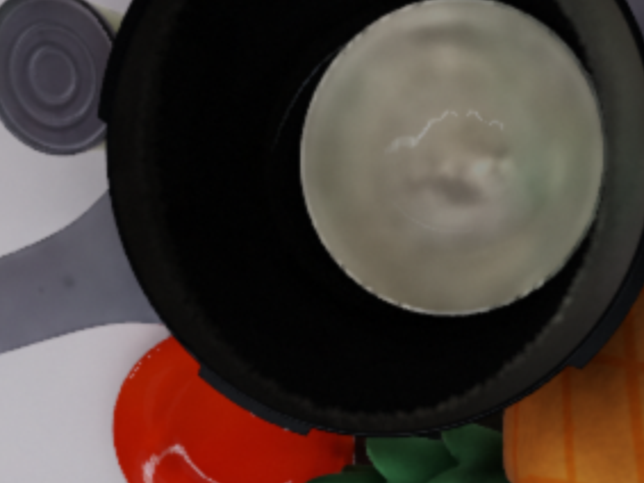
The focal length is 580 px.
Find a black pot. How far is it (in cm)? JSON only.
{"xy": [183, 105], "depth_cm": 14.7}
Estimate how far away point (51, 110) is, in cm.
15.6
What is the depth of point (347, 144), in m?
0.17
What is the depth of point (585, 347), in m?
0.11
